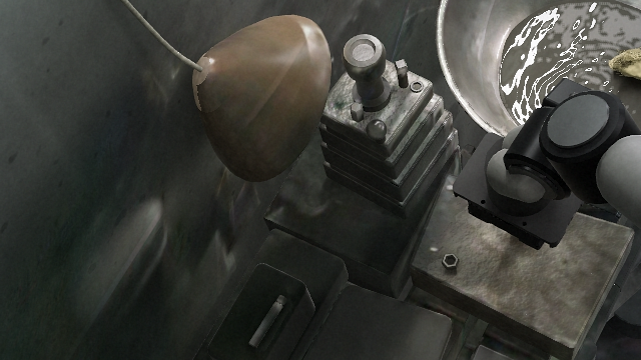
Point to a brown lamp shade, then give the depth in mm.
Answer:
(263, 109), 885 mm

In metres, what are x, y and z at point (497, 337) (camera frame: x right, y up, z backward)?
(0.170, -0.152, -1.033)

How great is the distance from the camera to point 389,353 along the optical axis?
1.025 meters

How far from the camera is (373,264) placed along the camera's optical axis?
103.3 cm

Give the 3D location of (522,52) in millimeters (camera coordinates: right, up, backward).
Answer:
(215, 136, -1143)

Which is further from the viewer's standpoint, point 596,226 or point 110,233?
point 596,226

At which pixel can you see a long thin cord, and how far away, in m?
(126, 4), 0.802 m

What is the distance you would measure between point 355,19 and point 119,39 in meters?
0.462

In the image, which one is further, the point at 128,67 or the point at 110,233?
the point at 110,233

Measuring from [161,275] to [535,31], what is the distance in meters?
0.472

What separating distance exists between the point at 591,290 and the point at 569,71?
0.255 metres

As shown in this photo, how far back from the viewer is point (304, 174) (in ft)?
3.571

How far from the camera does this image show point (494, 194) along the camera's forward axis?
89.2cm

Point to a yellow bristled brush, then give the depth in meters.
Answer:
(630, 66), 1.090 meters

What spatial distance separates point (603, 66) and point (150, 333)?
0.542m

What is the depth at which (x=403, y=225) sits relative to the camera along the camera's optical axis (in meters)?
1.047

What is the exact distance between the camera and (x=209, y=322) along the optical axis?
1.208 m

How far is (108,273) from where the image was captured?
958mm

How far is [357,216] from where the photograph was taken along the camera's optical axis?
3.473 ft

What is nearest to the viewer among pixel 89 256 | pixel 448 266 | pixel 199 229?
pixel 89 256
